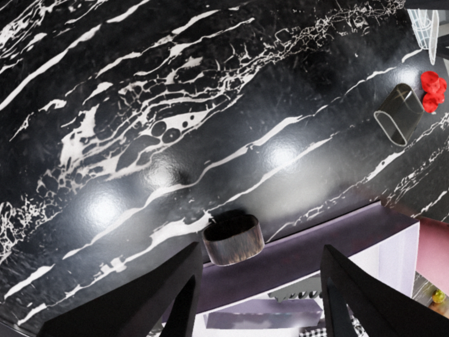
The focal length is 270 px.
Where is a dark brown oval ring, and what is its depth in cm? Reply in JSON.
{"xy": [238, 235], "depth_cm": 18.0}
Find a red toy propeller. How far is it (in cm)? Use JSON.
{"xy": [434, 82], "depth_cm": 22.4}
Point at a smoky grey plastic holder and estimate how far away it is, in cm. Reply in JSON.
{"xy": [400, 120], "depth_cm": 21.9}
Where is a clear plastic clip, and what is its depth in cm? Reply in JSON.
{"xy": [431, 29], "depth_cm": 16.4}
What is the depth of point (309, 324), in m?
0.235
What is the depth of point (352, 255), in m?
0.185
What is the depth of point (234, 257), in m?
0.183
